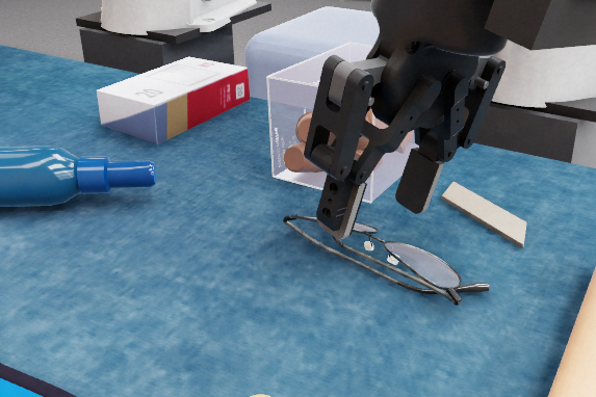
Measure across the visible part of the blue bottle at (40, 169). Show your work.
True size ~ 4.1 cm
Edge pixels: (40, 145), (40, 205)
Size in pixels = 205 - 145 = 60 px
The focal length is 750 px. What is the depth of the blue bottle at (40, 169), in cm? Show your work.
Distance = focal length * true size / size in pixels = 750 * 4.1 / 60 = 51.2 cm
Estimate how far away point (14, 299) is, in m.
0.429
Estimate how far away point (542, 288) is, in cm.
44.1
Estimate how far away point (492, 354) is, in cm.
38.7
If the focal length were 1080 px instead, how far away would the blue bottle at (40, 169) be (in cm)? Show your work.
Distance = focal length * true size / size in pixels = 1080 * 4.1 / 60 = 73.8 cm
